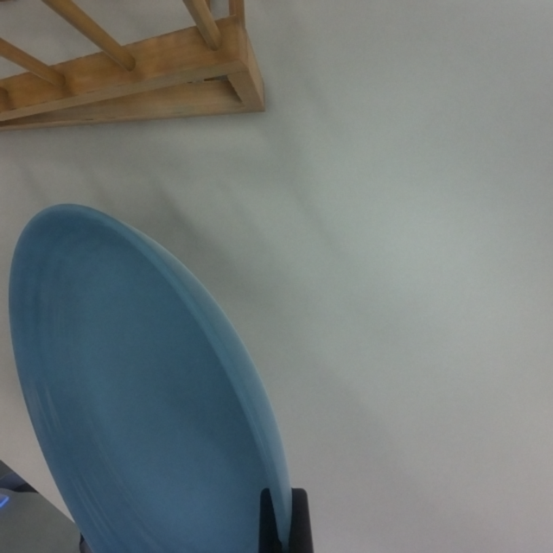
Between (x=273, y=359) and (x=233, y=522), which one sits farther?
(x=273, y=359)

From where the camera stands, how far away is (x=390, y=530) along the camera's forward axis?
0.354m

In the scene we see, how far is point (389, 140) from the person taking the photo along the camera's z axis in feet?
0.878

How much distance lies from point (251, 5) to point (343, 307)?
10.15 inches

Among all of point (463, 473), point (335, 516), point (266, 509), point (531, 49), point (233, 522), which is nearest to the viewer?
point (266, 509)

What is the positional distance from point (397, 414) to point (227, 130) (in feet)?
1.013

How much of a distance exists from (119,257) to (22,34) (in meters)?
0.272

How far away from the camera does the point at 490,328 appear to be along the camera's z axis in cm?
29.5

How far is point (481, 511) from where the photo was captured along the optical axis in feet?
1.110

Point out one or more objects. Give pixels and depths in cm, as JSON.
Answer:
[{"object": "wooden plate rack", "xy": [54, 94], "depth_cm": 22.1}, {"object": "blue plate", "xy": [135, 460], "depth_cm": 18.3}]

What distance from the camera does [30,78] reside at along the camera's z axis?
225 millimetres

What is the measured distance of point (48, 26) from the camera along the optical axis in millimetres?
272

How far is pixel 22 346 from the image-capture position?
0.197m

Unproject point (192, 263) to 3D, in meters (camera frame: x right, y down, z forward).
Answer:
(-0.079, -0.013, 0.307)

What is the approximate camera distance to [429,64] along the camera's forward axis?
0.830ft

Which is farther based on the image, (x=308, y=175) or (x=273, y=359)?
(x=273, y=359)

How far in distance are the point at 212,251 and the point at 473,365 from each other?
0.870 ft

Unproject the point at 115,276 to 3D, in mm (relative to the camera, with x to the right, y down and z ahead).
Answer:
(-78, 0, 158)
